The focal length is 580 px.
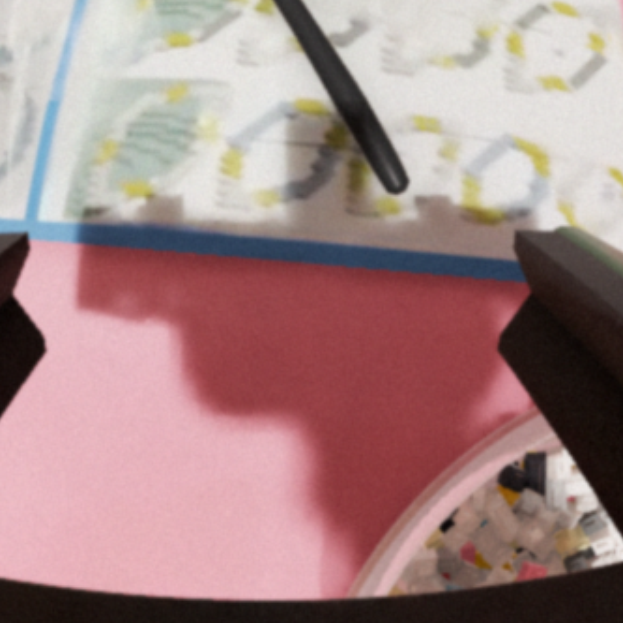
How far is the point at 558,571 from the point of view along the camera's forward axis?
0.520 feet

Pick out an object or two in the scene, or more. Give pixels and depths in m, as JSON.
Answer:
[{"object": "black hammer", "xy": [376, 148], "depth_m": 0.189}]

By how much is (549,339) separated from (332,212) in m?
0.124

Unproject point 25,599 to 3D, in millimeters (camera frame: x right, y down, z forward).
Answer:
(-13, 14, 23)

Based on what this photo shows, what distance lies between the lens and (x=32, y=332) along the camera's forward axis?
3.44 inches

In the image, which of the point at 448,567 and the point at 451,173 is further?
the point at 451,173

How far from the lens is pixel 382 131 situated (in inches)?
7.48

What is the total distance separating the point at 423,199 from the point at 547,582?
0.183m

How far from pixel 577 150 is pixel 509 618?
0.216 meters

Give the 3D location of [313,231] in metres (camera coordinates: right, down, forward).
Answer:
(0.001, -0.027, 0.196)

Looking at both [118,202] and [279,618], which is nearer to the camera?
[279,618]

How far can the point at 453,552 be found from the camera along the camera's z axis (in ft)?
0.512

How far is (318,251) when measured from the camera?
196mm

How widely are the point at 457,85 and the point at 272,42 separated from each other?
0.237 ft

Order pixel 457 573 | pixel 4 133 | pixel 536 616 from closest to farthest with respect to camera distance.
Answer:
pixel 536 616 → pixel 457 573 → pixel 4 133

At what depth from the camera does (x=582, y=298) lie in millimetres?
67

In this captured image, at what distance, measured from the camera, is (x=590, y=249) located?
0.257 ft

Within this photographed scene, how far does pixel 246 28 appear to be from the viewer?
0.203 meters
